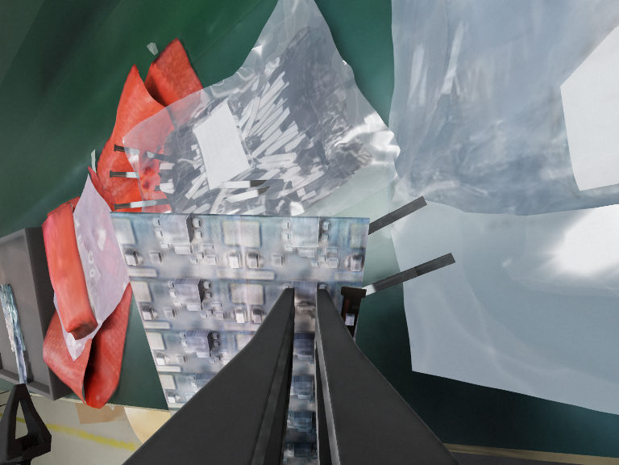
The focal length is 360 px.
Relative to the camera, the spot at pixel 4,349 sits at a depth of eighty centimetres.
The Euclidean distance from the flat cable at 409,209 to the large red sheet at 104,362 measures fifty-three centimetres.
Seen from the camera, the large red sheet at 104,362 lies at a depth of fifty-three centimetres.
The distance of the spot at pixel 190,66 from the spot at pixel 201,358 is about thirty centimetres.
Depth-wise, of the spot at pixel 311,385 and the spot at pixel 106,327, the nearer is the spot at pixel 311,385.
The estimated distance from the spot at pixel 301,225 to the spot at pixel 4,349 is one hundred two centimetres.
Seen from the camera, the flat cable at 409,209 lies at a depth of twenty-one centimetres.
